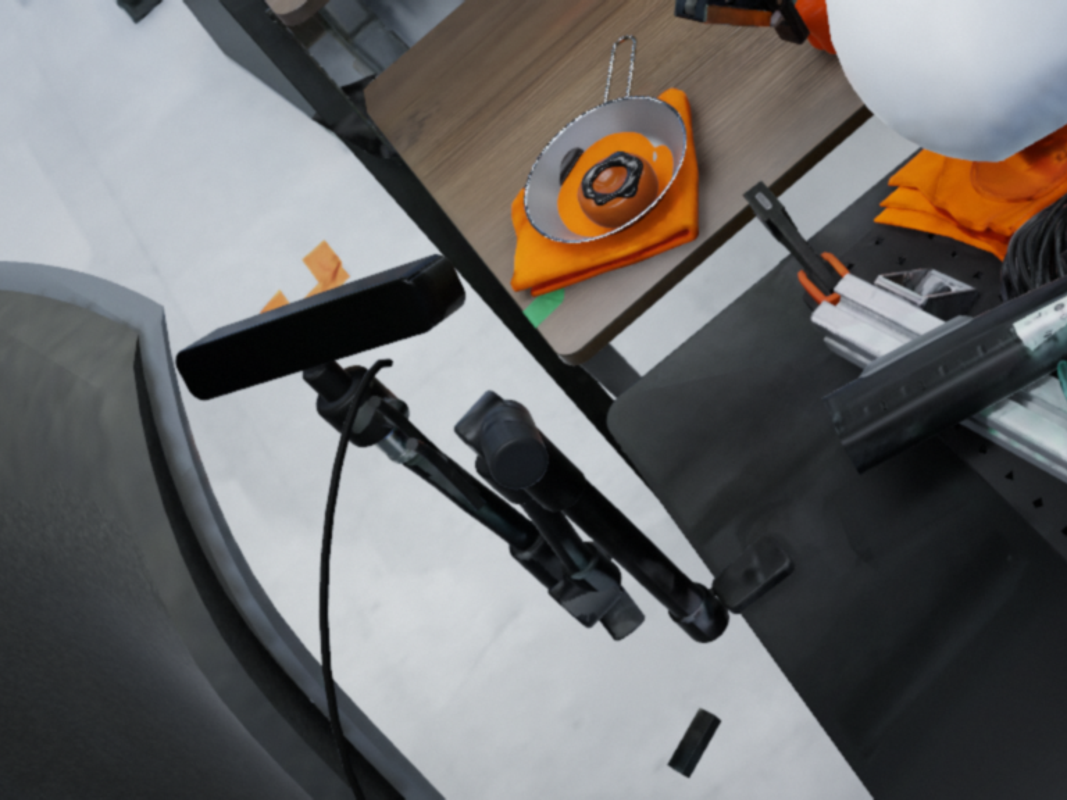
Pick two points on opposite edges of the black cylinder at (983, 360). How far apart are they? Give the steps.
Physical span ≈ 5.4 cm
Opposite edges: (960, 315), (1003, 399)
Apparent span = √((1003 − 960)² + (399 − 315)²) = 94 px
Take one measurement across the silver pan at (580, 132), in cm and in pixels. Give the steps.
Physical span ≈ 13.5 cm
Opposite edges: (557, 241), (654, 97)
Apparent span = √((654 − 557)² + (241 − 97)²) = 174 px
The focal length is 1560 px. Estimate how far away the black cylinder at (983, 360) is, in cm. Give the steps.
Depth = focal length × physical span ÷ apparent span = 1560 × 5.4 ÷ 94 = 89.6 cm
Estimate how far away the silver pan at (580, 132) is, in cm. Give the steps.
Depth = focal length × physical span ÷ apparent span = 1560 × 13.5 ÷ 174 = 121.0 cm
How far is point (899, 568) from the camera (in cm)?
90.2
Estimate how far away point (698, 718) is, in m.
0.99
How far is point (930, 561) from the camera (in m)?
0.90
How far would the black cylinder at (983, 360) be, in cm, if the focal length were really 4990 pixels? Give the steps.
Depth = focal length × physical span ÷ apparent span = 4990 × 5.4 ÷ 94 = 286.7 cm
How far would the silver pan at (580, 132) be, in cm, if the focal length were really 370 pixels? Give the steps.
Depth = focal length × physical span ÷ apparent span = 370 × 13.5 ÷ 174 = 28.7 cm
